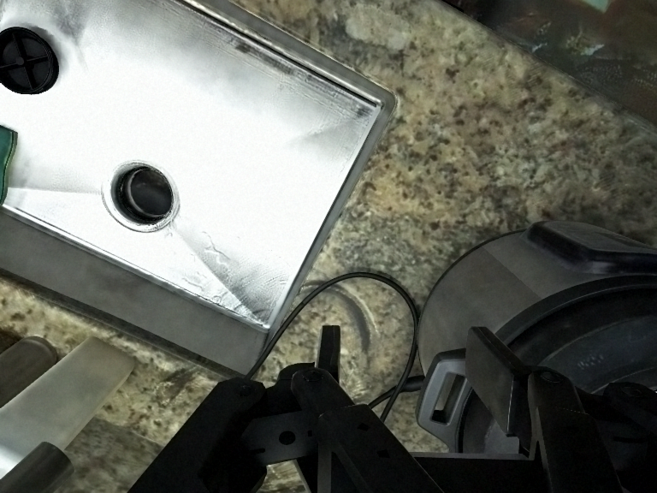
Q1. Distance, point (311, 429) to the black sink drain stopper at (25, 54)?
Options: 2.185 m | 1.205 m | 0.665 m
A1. 0.665 m

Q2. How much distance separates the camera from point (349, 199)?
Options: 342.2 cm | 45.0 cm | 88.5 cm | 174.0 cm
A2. 45.0 cm

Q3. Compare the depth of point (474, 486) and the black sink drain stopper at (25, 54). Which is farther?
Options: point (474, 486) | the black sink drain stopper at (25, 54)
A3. the black sink drain stopper at (25, 54)

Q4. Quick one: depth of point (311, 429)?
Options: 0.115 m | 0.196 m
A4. 0.115 m

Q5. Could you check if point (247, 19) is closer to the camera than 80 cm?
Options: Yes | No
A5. Yes

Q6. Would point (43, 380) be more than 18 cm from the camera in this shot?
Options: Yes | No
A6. Yes

